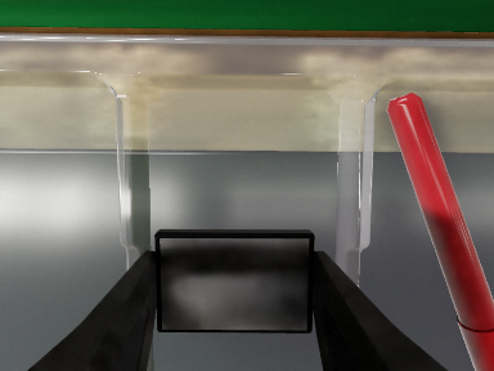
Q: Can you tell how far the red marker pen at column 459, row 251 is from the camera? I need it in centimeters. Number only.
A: 11.2
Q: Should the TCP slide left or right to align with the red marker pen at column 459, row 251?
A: right
